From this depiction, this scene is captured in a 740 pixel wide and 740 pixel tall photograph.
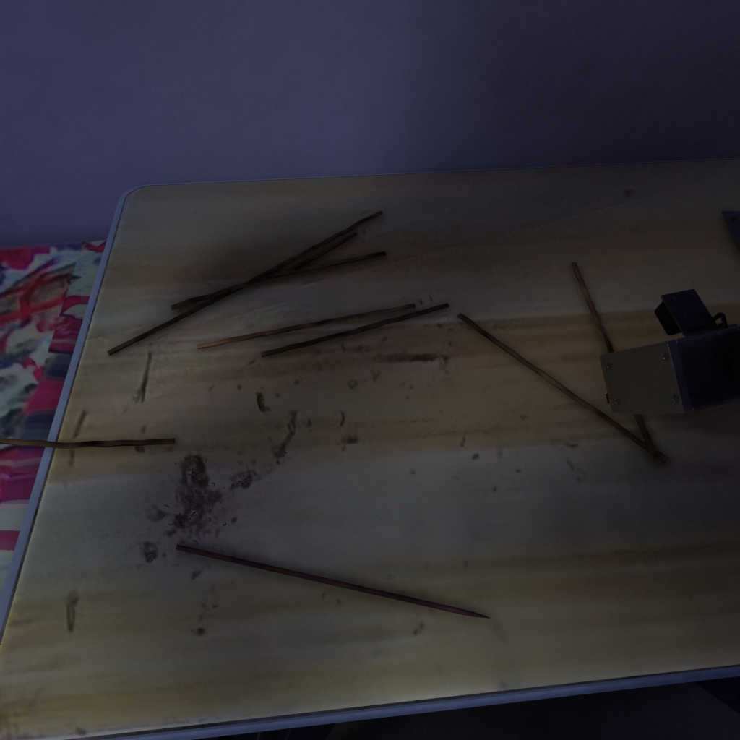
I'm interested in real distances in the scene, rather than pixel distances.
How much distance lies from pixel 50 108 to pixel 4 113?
0.05m

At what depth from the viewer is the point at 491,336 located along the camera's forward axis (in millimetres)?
532

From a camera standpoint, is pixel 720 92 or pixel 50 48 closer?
pixel 50 48

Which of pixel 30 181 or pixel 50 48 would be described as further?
pixel 30 181

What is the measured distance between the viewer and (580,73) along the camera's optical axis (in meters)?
0.66

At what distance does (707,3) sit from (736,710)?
1049mm

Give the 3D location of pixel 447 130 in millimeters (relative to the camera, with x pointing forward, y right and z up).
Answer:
(699, 96, 296)

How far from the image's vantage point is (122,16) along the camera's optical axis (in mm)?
579

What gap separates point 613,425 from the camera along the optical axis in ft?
1.53

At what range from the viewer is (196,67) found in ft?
2.04

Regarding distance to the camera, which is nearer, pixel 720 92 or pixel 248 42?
pixel 248 42

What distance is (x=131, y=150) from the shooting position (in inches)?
27.02

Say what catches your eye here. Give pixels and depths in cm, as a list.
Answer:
- long thin wooden stick [596,412]: 47.4 cm
- loose stick [160,327]: 54.1 cm

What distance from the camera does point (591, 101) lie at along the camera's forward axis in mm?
686

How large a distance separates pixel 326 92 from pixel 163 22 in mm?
181

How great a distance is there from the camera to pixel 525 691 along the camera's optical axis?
0.34m

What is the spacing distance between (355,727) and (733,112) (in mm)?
857

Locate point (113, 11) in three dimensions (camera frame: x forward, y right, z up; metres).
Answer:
(0.575, -0.261, 0.365)
